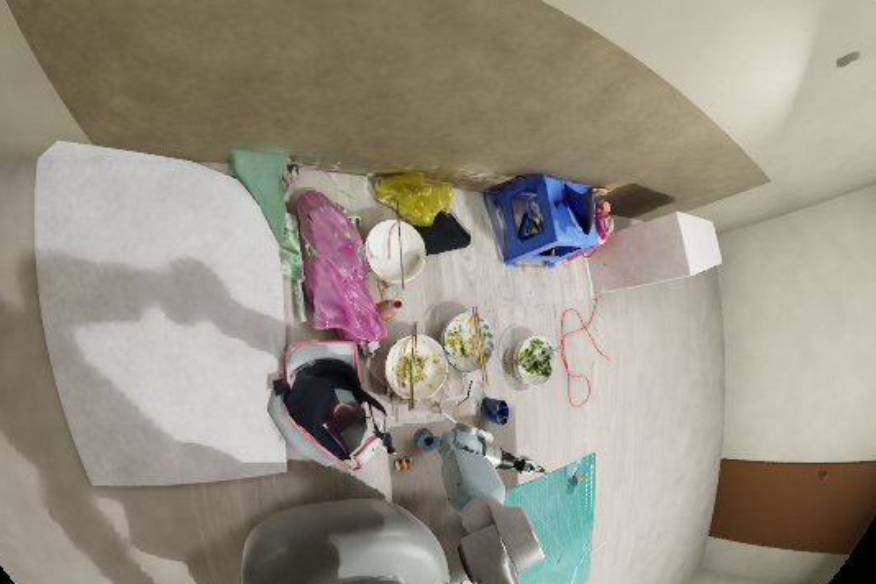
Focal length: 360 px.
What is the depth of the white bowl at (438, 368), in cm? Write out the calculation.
True size ≈ 17.9 cm
Opposite edges: (429, 396), (433, 338)
Size in the image = √((433 − 429)² + (396 − 338)²) = 58 px
Depth = focal length × true size ÷ size in the image = 360 × 17.9 ÷ 58 = 111.1 cm
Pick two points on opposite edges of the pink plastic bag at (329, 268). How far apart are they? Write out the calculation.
True size ≈ 21.7 cm
Opposite edges: (292, 277), (365, 260)
Size in the image = √((365 − 292)² + (277 − 260)²) = 75 px
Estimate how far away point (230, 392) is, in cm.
84.1
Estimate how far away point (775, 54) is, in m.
0.453
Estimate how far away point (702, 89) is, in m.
0.645
